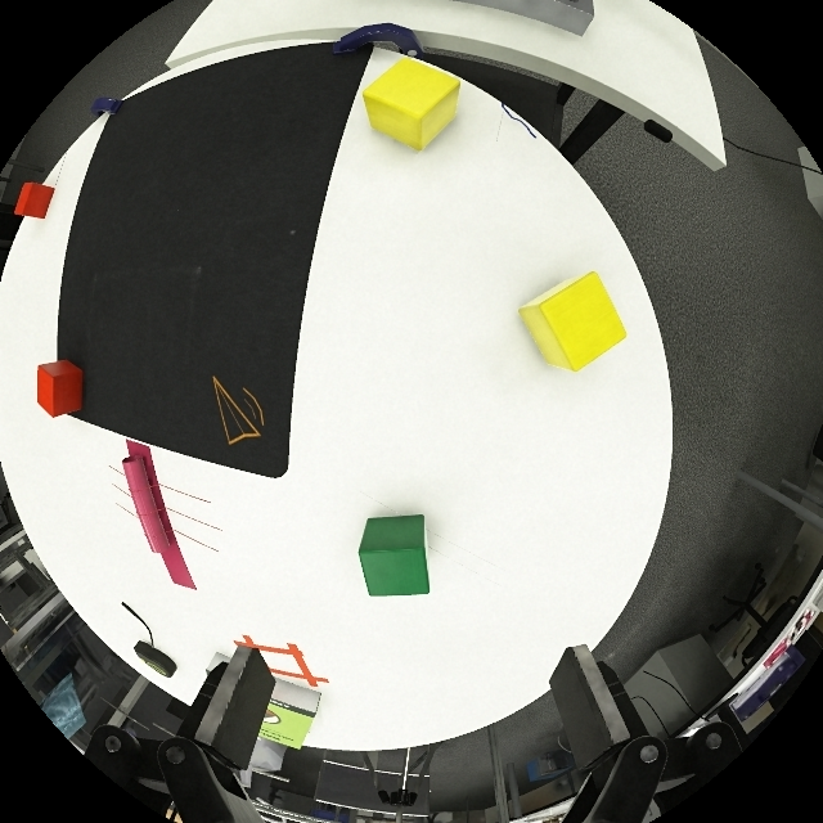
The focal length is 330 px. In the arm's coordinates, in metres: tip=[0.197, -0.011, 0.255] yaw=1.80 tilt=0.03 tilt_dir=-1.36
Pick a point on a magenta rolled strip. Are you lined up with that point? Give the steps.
Magenta rolled strip: at (162, 543)
Going straight down, the gripper lands at: (417, 456)
Error right in the image ≈ -0.282 m
Error up in the image ≈ -0.112 m
Image right, in the arm's axes = (cos(yaw), sin(yaw)) = (cos(1.80), sin(1.80)) = (-0.227, 0.974)
Image up, in the arm's axes = (-sin(yaw), cos(yaw)) = (-0.974, -0.227)
Move = error right × image right + error up × image up = -0.282 × (-0.227, 0.974) + (-0.112) × (-0.974, -0.227) = (0.173, -0.249) m
New position = tip + move = (0.197, -0.011) + (0.173, -0.249) = (0.370, -0.260) m
Distance to move = √(0.173² + (-0.249)²) = 0.303 m
Lined up (within 0.02 m)? 0.303 ≥ 0.02, so no
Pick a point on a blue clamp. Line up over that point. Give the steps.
Blue clamp: at (403, 43)
Going straight down, the gripper lands at: (417, 456)
Error right in the image ≈ -0.013 m
Error up in the image ≈ 0.377 m
Image right, in the arm's axes = (cos(yaw), sin(yaw)) = (cos(1.80), sin(1.80)) = (-0.227, 0.974)
Image up, in the arm's axes = (-sin(yaw), cos(yaw)) = (-0.974, -0.227)
Move = error right × image right + error up × image up = -0.013 × (-0.227, 0.974) + 0.377 × (-0.974, -0.227) = (-0.364, -0.098) m
New position = tip + move = (0.197, -0.011) + (-0.364, -0.098) = (-0.167, -0.109) m
Distance to move = √((-0.364)² + (-0.098)²) = 0.377 m
Lined up before the move (within 0.02 m)? 0.377 ≥ 0.02, so no
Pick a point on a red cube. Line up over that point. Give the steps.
Red cube: at (54, 401)
Going straight down, the gripper lands at: (417, 456)
Error right in the image ≈ -0.396 m
Error up in the image ≈ 0.056 m
Image right, in the arm's axes = (cos(yaw), sin(yaw)) = (cos(1.80), sin(1.80)) = (-0.227, 0.974)
Image up, in the arm's axes = (-sin(yaw), cos(yaw)) = (-0.974, -0.227)
Move = error right × image right + error up × image up = -0.396 × (-0.227, 0.974) + 0.056 × (-0.974, -0.227) = (0.035, -0.398) m
New position = tip + move = (0.197, -0.011) + (0.035, -0.398) = (0.232, -0.409) m
Distance to move = √(0.035² + (-0.398)²) = 0.400 m
Lined up before the move (within 0.02 m)? 0.400 ≥ 0.02, so no
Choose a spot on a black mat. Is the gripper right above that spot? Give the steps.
Black mat: at (221, 226)
Going straight down, the gripper lands at: (417, 456)
Error right in the image ≈ -0.164 m
Error up in the image ≈ 0.194 m
Image right, in the arm's axes = (cos(yaw), sin(yaw)) = (cos(1.80), sin(1.80)) = (-0.227, 0.974)
Image up, in the arm's axes = (-sin(yaw), cos(yaw)) = (-0.974, -0.227)
Move = error right × image right + error up × image up = -0.164 × (-0.227, 0.974) + 0.194 × (-0.974, -0.227) = (-0.152, -0.204) m
New position = tip + move = (0.197, -0.011) + (-0.152, -0.204) = (0.045, -0.215) m
Distance to move = √((-0.152)² + (-0.204)²) = 0.254 m
Lined up (within 0.02 m)? 0.254 ≥ 0.02, so no
